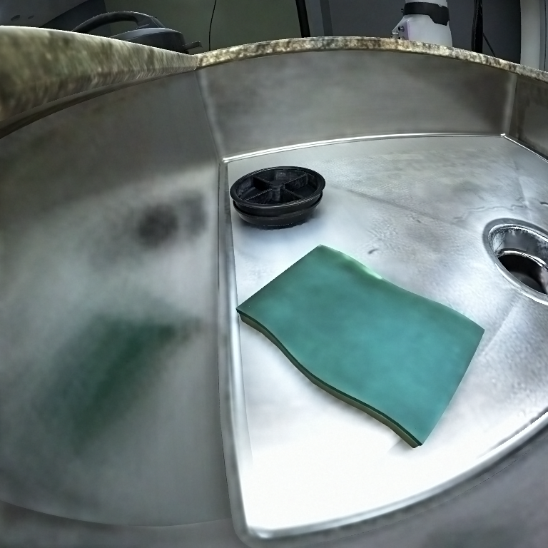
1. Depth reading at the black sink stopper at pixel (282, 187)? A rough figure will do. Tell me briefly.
Estimated at 24 cm.
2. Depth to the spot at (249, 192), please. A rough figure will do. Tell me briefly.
26 cm or so.
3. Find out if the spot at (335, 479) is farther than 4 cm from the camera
yes
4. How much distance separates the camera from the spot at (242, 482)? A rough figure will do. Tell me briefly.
9 cm from the camera.
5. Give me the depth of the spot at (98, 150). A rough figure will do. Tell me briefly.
Depth: 6 cm.
